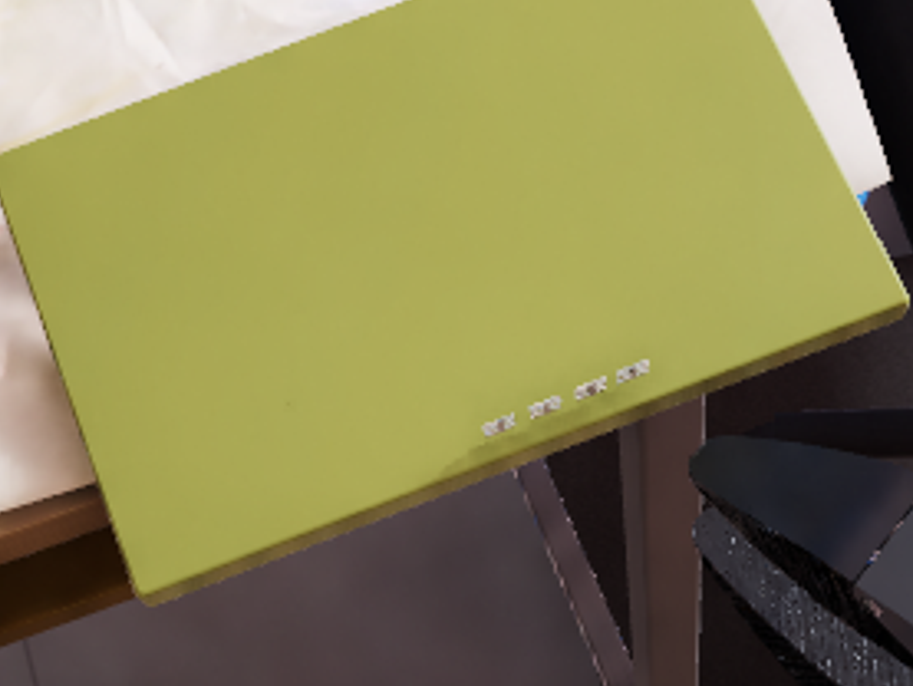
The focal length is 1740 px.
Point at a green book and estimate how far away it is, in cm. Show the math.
Location: (489, 278)
Edges: (63, 384), (807, 99)
Span in the image = √((807 - 63)² + (384 - 99)²) = 797 px
True span ≈ 20.3 cm
Depth = focal length × true span / span in the image = 1740 × 20.3 / 797 = 44.3 cm
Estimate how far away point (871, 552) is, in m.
0.341
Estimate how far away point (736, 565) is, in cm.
41.4
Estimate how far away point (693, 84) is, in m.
0.453
